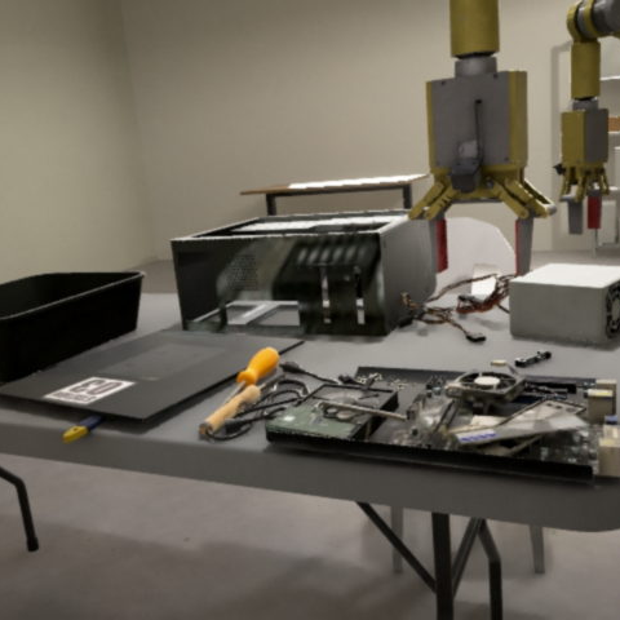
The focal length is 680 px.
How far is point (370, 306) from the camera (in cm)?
112.0
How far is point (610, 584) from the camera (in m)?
1.579
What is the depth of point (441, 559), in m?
0.952
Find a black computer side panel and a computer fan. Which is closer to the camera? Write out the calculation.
Black computer side panel: at (189, 361), depth ≈ 105.5 cm
Computer fan: at (485, 390), depth ≈ 74.8 cm
Compare the depths: 74.8 < 105.5
Answer: computer fan
